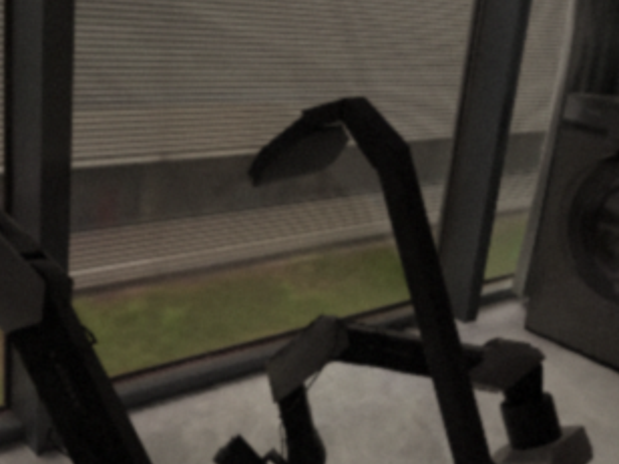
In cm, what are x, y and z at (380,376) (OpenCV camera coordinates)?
(21.0, 42.3, 243.9)

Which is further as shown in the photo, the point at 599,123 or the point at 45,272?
the point at 599,123

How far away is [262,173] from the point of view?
102.3 cm

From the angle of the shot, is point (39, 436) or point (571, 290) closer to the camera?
point (39, 436)

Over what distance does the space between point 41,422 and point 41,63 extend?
31.32 inches

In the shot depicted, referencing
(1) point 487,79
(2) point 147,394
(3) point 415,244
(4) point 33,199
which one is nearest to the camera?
(3) point 415,244

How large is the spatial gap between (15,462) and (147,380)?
1.319 feet

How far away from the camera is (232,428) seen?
2.11 metres

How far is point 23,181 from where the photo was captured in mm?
1805

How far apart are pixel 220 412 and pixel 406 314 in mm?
847

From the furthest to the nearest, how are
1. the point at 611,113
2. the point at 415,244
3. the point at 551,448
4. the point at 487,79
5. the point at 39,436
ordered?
the point at 487,79, the point at 611,113, the point at 39,436, the point at 551,448, the point at 415,244

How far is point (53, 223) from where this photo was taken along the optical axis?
70.35 inches

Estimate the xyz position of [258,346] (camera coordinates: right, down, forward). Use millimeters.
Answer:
(-147, 333, 2456)

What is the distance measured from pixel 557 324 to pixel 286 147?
78.48 inches

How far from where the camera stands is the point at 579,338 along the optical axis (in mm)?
2699

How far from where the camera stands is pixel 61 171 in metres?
1.76

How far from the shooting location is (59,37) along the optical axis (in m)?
1.67

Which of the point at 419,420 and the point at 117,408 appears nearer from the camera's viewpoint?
the point at 117,408

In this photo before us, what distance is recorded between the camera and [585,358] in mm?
2693

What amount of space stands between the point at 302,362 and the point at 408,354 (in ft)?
0.53

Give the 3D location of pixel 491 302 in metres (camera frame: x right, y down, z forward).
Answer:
(0.677, 0.262, 3.066)

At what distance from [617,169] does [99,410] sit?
6.678 feet

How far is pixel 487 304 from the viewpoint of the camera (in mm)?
3052
